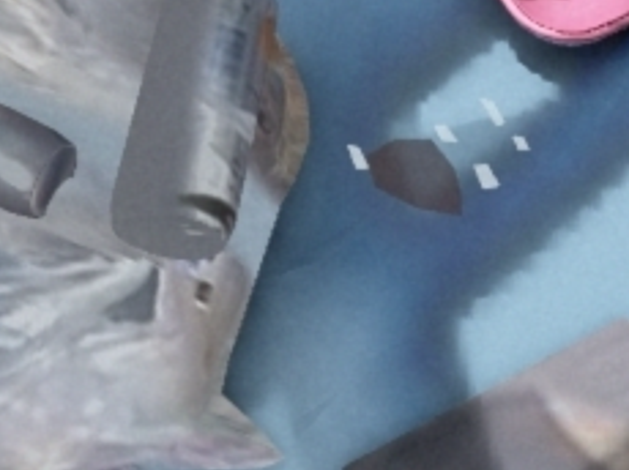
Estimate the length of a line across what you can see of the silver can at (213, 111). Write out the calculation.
Actual size ≈ 5.7 cm
Opposite edges: (139, 93), (257, 123)
Apparent size = √((257 - 139)² + (123 - 93)²) = 122 px
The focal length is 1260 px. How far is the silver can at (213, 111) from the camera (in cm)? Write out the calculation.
Distance = focal length · actual size / apparent size = 1260 · 5.7 / 122 = 58.9 cm
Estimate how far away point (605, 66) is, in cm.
71.4
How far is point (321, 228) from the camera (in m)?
0.674
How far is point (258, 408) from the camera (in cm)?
62.8
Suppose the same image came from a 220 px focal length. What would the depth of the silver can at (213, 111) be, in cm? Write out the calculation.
Distance = focal length · actual size / apparent size = 220 · 5.7 / 122 = 10.3 cm
